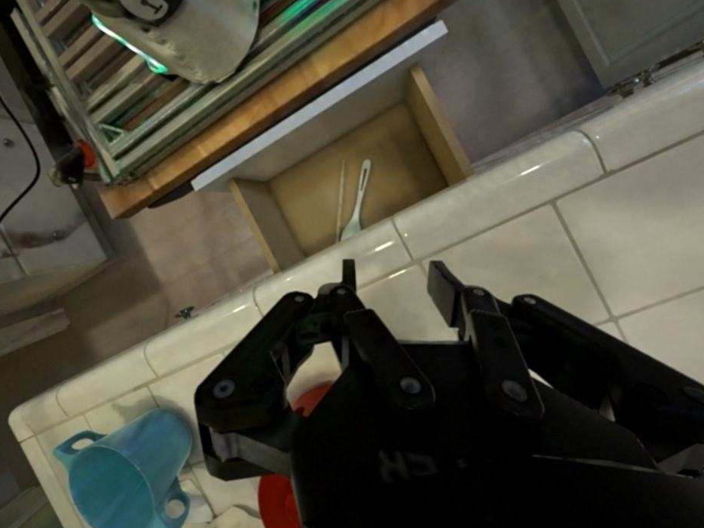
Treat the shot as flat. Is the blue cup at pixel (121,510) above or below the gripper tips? below
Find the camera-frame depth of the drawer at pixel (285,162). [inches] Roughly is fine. 16 inches
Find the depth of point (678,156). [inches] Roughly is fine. 8 inches
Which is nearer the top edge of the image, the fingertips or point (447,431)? the fingertips
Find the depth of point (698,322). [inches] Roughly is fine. 8 inches
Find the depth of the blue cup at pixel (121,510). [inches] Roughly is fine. 11 inches
